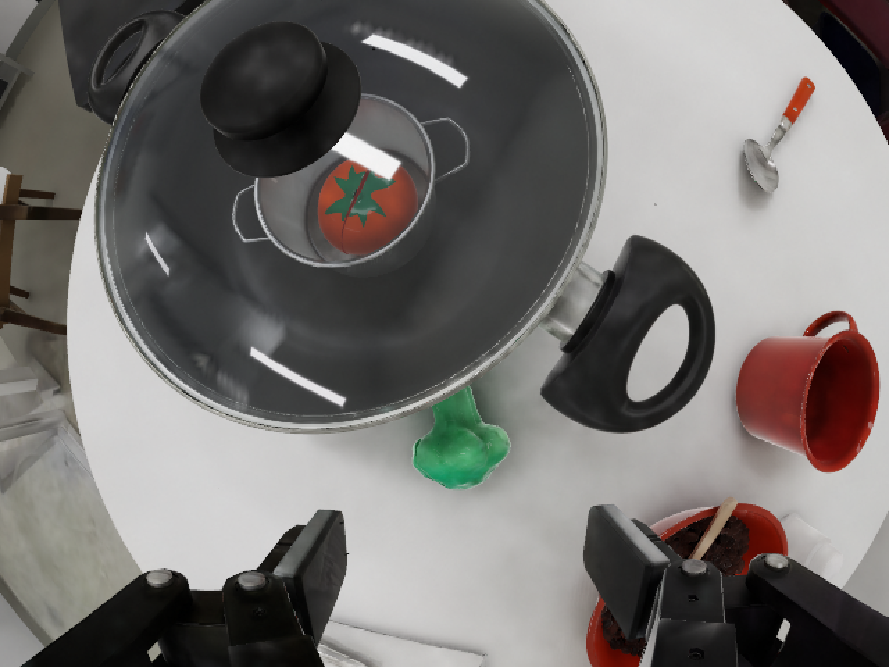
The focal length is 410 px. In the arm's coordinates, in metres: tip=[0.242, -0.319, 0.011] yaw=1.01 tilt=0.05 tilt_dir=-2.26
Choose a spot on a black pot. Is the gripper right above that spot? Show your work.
Black pot: pixel (595, 361)
Going straight down, the gripper lands at: (466, 443)
Error right in the picture ≈ 0.048 m
Error up in the picture ≈ 0.047 m
Picture right, in the arm's axes = (cos(yaw), sin(yaw)) = (cos(1.01), sin(1.01)) = (0.532, 0.847)
Picture up, in the arm's axes = (-sin(yaw), cos(yaw)) = (-0.847, 0.532)
Move = error right * picture right + error up * picture up = 0.048 * (0.532, 0.847) + 0.047 * (-0.847, 0.532) = (-0.014, 0.066) m
Target = tip + move = (0.242, -0.319) + (-0.014, 0.066) = (0.228, -0.253) m
Distance to move = sqrt((-0.014)^2 + 0.066^2) = 0.067 m
Lined up (within 0.02 m)? 0.067 >= 0.02, so no
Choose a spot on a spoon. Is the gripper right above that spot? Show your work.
Spoon: pixel (757, 164)
Going straight down, the gripper lands at: (466, 443)
Error right in the picture ≈ 0.234 m
Error up in the picture ≈ 0.190 m
Picture right, in the arm's axes = (cos(yaw), sin(yaw)) = (cos(1.01), sin(1.01)) = (0.532, 0.847)
Picture up, in the arm's axes = (-sin(yaw), cos(yaw)) = (-0.847, 0.532)
Move = error right * picture right + error up * picture up = 0.234 * (0.532, 0.847) + 0.190 * (-0.847, 0.532) = (-0.036, 0.299) m
Target = tip + move = (0.242, -0.319) + (-0.036, 0.299) = (0.206, -0.020) m
Distance to move = sqrt((-0.036)^2 + 0.299^2) = 0.301 m
Lined up (within 0.02 m)? 0.301 >= 0.02, so no
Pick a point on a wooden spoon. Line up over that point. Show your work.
Wooden spoon: pixel (699, 552)
Going straight down, the gripper lands at: (466, 443)
Error right in the picture ≈ 0.156 m
Error up in the picture ≈ -0.087 m
Picture right, in the arm's axes = (cos(yaw), sin(yaw)) = (cos(1.01), sin(1.01)) = (0.532, 0.847)
Picture up, in the arm's axes = (-sin(yaw), cos(yaw)) = (-0.847, 0.532)
Move = error right * picture right + error up * picture up = 0.156 * (0.532, 0.847) + (-0.087) * (-0.847, 0.532) = (0.157, 0.086) m
Target = tip + move = (0.242, -0.319) + (0.157, 0.086) = (0.399, -0.233) m
Distance to move = sqrt(0.157^2 + 0.086^2) = 0.179 m
Lined up to begin with (within 0.02 m)? 0.179 >= 0.02, so no
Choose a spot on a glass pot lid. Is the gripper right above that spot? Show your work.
Glass pot lid: pixel (250, 286)
Going straight down, the gripper lands at: (466, 443)
Error right in the picture ≈ -0.076 m
Error up in the picture ≈ 0.075 m
Picture right, in the arm's axes = (cos(yaw), sin(yaw)) = (cos(1.01), sin(1.01)) = (0.532, 0.847)
Picture up, in the arm's axes = (-sin(yaw), cos(yaw)) = (-0.847, 0.532)
Move = error right * picture right + error up * picture up = -0.076 * (0.532, 0.847) + 0.075 * (-0.847, 0.532) = (-0.104, -0.024) m
Target = tip + move = (0.242, -0.319) + (-0.104, -0.024) = (0.138, -0.343) m
Distance to move = sqrt((-0.104)^2 + (-0.024)^2) = 0.107 m
Lined up (within 0.02 m)? 0.107 >= 0.02, so no
